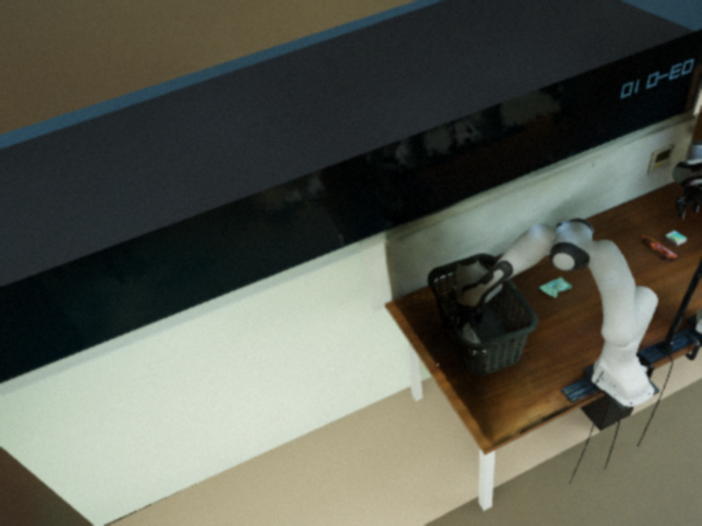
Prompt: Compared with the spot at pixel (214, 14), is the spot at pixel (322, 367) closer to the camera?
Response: no

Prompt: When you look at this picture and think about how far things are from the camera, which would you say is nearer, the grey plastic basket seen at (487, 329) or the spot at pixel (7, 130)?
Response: the spot at pixel (7, 130)

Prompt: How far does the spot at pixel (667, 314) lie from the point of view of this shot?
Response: 2.40 m

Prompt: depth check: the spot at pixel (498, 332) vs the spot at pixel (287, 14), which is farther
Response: the spot at pixel (498, 332)

